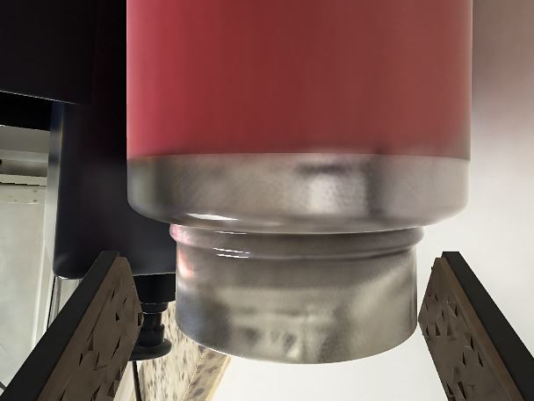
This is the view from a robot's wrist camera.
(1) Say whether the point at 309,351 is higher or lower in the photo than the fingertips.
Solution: Lower
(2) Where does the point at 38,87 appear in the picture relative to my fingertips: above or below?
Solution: Above
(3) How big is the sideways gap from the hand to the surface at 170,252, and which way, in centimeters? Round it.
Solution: Left by 4 cm
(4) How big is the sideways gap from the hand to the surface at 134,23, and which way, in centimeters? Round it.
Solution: Left by 3 cm
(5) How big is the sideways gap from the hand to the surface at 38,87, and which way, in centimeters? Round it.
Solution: Left by 7 cm
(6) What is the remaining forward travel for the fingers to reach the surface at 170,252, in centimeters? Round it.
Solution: 3 cm
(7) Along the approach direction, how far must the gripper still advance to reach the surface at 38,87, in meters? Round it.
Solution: 0.03 m
